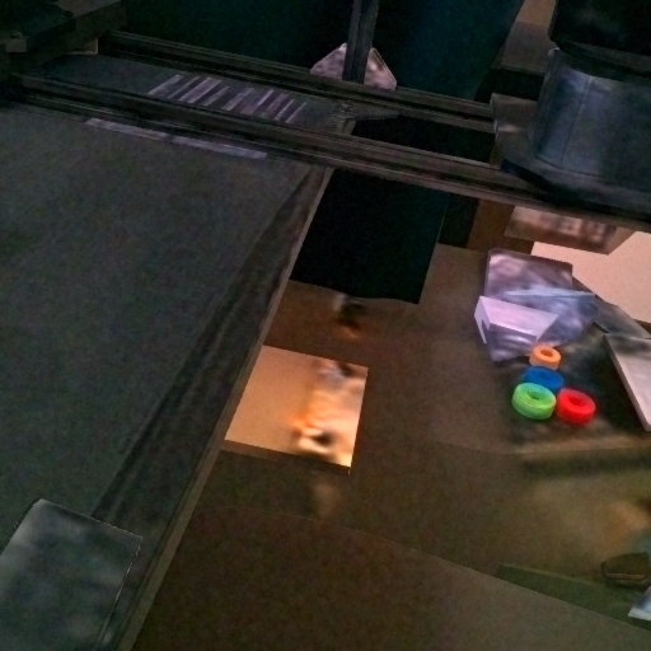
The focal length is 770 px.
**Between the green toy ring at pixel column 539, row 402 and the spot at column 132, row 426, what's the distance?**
Around 494 mm, point to point.

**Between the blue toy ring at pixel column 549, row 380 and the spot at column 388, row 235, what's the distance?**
Around 220 mm, point to point.

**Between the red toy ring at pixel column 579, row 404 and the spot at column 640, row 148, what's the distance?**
Around 278 mm, point to point.

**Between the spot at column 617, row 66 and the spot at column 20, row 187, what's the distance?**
Around 369 mm, point to point.

